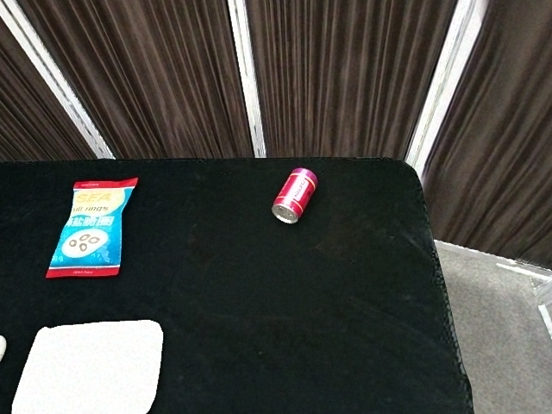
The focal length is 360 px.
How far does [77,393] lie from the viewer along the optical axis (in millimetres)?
480

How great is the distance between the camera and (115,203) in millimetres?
654

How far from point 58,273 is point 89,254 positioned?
66 millimetres

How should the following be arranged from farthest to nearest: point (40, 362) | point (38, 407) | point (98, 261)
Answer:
1. point (98, 261)
2. point (40, 362)
3. point (38, 407)

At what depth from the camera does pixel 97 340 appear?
51.9 cm

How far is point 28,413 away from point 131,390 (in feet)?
0.444

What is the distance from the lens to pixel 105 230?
61.8 cm

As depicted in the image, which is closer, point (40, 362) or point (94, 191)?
point (40, 362)

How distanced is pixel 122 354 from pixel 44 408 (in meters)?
0.111

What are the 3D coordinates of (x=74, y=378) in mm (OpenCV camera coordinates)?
(-275, 233, 491)

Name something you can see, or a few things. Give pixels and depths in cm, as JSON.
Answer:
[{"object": "red drink can", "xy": [296, 199], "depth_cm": 59.9}]

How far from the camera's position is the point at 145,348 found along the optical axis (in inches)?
20.01

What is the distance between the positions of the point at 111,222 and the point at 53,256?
0.105 metres

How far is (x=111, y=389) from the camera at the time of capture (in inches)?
18.89

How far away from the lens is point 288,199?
596 millimetres

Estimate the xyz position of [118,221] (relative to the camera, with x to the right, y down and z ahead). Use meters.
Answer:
(-0.280, 0.025, 0.641)

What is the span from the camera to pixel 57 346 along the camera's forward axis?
51.8cm

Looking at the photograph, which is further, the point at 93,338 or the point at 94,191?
the point at 94,191
